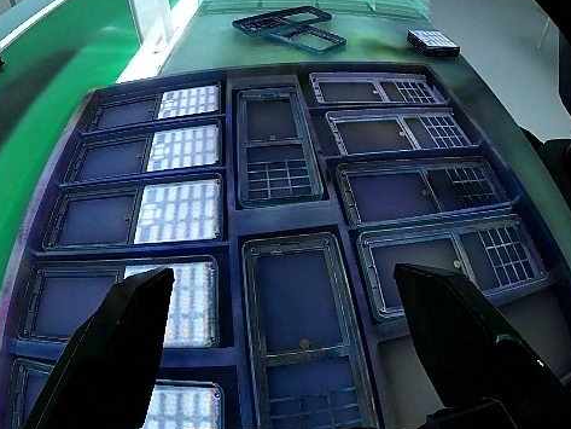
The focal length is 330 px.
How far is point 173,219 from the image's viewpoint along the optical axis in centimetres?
20.3

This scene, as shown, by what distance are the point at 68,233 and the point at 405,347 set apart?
0.749ft

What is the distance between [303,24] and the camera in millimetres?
380

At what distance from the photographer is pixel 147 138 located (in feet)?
0.825

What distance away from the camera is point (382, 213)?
211mm

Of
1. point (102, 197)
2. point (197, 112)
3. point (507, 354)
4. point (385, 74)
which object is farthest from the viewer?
point (385, 74)

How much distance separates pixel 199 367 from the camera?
0.147 m

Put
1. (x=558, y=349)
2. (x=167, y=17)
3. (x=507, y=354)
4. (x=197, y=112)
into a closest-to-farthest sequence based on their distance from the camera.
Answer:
(x=507, y=354) → (x=558, y=349) → (x=197, y=112) → (x=167, y=17)

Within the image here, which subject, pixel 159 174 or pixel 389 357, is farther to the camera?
pixel 159 174

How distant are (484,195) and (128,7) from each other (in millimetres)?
696

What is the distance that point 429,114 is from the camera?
27.6 centimetres

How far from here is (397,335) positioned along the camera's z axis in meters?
0.155

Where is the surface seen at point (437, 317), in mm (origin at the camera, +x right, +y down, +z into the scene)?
(41, 28, 80)

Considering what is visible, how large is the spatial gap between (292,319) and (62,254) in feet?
0.500

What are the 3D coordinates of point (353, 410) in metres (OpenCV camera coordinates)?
(0.033, 0.096, 0.140)

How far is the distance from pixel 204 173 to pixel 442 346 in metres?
0.185

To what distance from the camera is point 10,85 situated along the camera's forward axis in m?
0.366

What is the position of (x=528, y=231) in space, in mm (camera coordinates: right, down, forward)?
(178, 14, 196)

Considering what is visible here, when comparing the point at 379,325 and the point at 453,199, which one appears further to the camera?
the point at 453,199

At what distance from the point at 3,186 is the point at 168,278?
0.917ft

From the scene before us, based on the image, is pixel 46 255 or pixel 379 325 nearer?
pixel 379 325

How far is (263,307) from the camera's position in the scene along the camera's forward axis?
0.570 ft

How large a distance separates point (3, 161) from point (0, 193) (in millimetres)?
55
